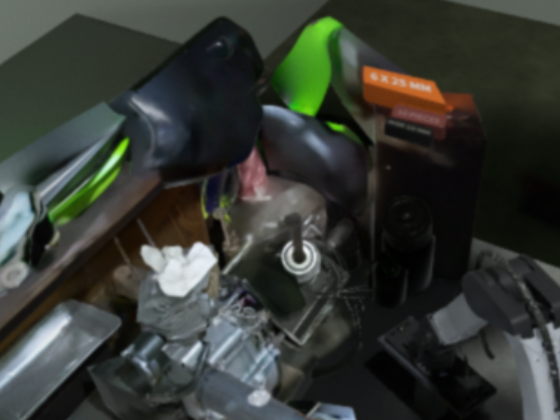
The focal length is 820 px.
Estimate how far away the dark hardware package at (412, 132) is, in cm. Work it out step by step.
Actual size ≈ 9.5 cm
Opposite edges: (385, 125), (433, 139)
Size in the image = √((433 − 385)² + (139 − 125)²) = 50 px
Depth = focal length × actual size / size in the image = 820 × 9.5 / 50 = 155.8 cm
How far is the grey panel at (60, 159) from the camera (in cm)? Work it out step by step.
Actual size ≈ 8.7 cm
Opposite edges: (44, 135), (75, 182)
Size in the image = √((75 − 44)² + (182 − 135)²) = 56 px
Depth = focal length × actual size / size in the image = 820 × 8.7 / 56 = 127.4 cm
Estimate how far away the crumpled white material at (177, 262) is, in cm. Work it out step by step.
Actual size ≈ 9.5 cm
Opposite edges: (158, 274), (205, 246)
Size in the image = √((205 − 158)² + (274 − 246)²) = 55 px
Depth = focal length × actual size / size in the image = 820 × 9.5 / 55 = 141.6 cm
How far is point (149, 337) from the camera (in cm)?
134.1
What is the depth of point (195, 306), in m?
1.313
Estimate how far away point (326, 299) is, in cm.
159.1
